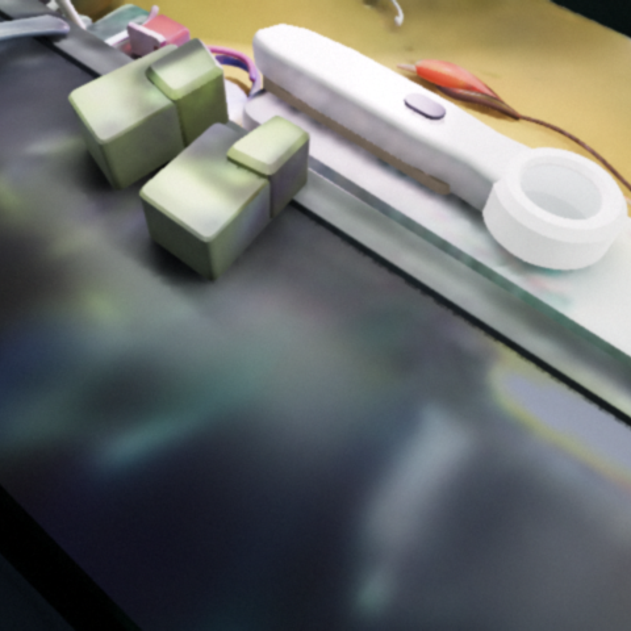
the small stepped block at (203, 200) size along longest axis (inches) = 1.4
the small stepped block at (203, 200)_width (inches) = 0.9
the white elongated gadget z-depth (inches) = 8.3
